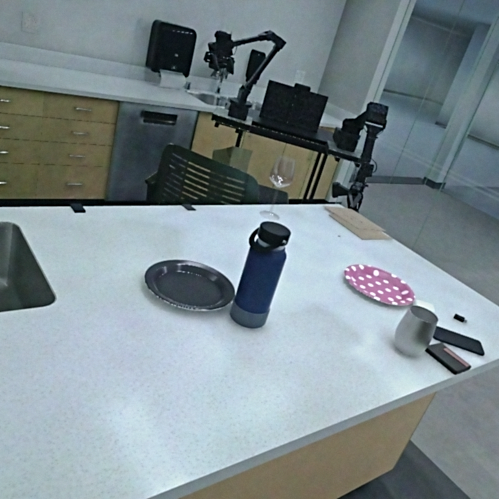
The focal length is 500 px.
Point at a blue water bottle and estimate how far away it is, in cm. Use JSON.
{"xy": [256, 297], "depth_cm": 112.4}
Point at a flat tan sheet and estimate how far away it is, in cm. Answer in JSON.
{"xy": [347, 213], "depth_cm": 208.3}
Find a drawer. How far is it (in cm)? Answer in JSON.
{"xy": [91, 105], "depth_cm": 315.3}
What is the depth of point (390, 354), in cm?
122.6
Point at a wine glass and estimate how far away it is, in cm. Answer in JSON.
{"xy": [281, 176], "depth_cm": 173.2}
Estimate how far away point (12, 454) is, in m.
0.724
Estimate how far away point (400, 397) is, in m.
1.084
